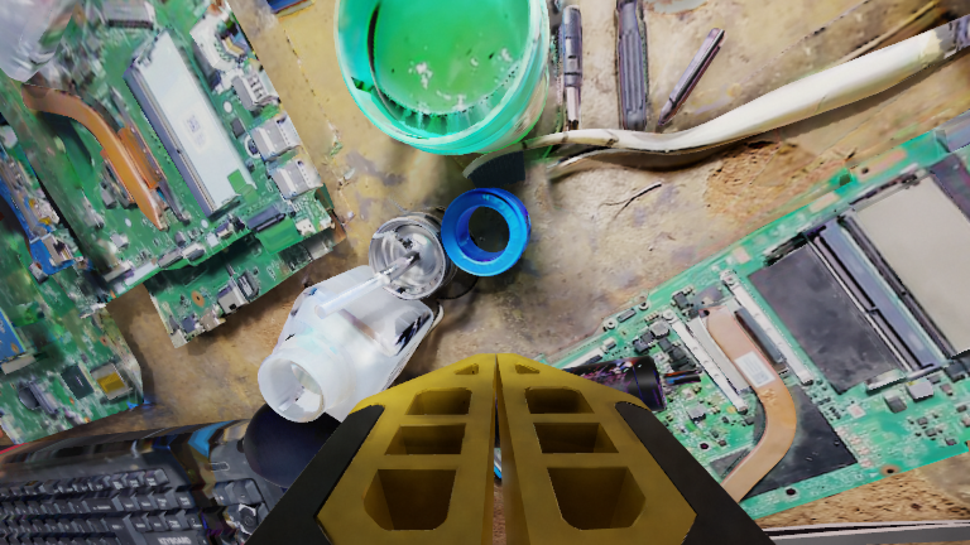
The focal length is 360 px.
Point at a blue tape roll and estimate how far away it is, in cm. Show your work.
Location: (512, 213)
Opposite edges: (441, 232), (530, 232)
Apparent span = 530 − 441 = 89 px
Actual span ≈ 4.2 cm
Distance from the camera = focal length × actual span ÷ apparent span = 360 × 4.2 ÷ 89 = 17.0 cm
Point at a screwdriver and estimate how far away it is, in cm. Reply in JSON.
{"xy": [637, 110], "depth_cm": 14.4}
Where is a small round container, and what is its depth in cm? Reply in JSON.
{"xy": [417, 256], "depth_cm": 17.9}
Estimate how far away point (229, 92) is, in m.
0.154
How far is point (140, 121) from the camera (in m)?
0.173
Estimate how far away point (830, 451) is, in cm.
16.2
